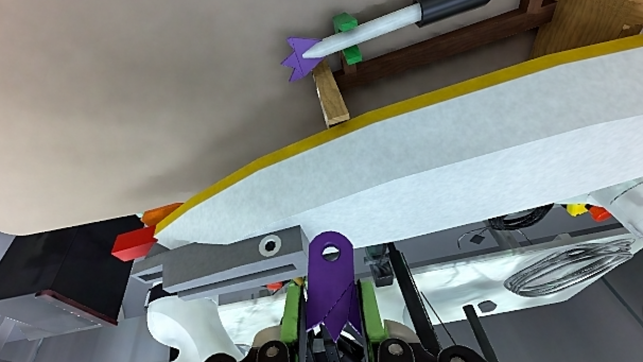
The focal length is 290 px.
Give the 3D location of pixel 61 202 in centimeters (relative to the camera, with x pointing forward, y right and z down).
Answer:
(35.3, -35.1, 2.8)

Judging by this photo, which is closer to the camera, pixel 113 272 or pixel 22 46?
pixel 22 46

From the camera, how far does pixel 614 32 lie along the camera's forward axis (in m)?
0.241

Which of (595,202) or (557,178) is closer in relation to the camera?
(557,178)

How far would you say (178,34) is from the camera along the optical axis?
241 millimetres

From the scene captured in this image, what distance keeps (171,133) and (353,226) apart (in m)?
0.227

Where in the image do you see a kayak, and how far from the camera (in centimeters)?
[348, 175], 22.2 centimeters

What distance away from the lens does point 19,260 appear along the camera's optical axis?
3.761 feet

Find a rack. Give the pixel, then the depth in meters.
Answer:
[591, 3], 0.251 meters

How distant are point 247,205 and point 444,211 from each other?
0.548 feet

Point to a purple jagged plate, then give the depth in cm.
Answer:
(339,283), 14.8 cm

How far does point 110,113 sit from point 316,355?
32.8 centimetres

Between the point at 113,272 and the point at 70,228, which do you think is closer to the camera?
the point at 70,228

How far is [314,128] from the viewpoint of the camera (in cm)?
34.6

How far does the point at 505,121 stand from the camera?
0.212m

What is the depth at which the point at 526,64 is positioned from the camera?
0.736ft

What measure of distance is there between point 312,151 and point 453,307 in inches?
45.95

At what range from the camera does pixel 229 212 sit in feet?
0.805

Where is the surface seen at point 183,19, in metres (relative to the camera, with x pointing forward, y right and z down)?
(0.234, -0.119, -0.137)

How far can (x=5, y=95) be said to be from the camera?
9.63 inches
